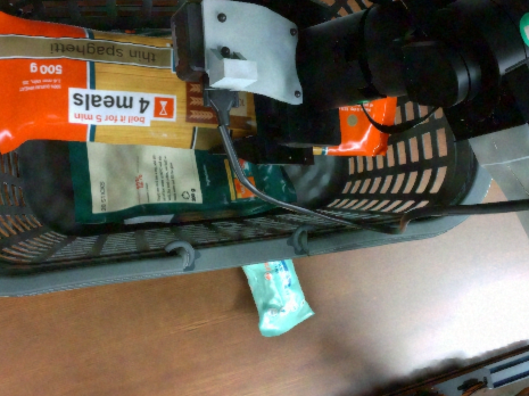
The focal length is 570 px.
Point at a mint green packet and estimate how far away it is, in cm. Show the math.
Position in the image: (281, 308)
Edges: (254, 302), (301, 289)
Span in the image = sqrt((301 - 254)^2 + (302 - 289)^2) = 49 px
Physical span: about 5.7 cm
Depth = focal length * physical span / span in the image = 570 * 5.7 / 49 = 66.3 cm
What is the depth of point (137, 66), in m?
0.411
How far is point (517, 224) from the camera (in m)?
0.813
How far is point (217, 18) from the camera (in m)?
0.330
